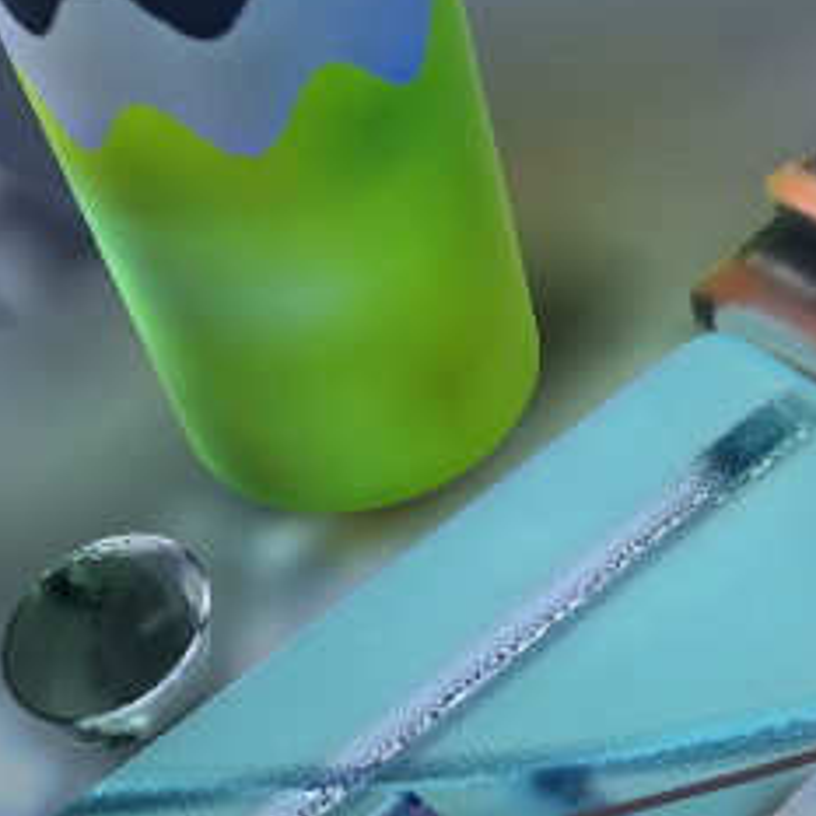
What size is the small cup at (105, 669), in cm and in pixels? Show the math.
True span ≈ 3.2 cm
Endpoints: (105, 539), (105, 748)
Span in the image = 748 − 539 = 209 px
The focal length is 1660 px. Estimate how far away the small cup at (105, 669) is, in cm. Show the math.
Depth = focal length × true span / span in the image = 1660 × 3.2 / 209 = 25.4 cm
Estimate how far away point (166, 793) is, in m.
0.224
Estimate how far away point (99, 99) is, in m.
0.206
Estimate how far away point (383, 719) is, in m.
0.228
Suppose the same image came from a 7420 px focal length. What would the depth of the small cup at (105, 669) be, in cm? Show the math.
Depth = focal length × true span / span in the image = 7420 × 3.2 / 209 = 113.6 cm
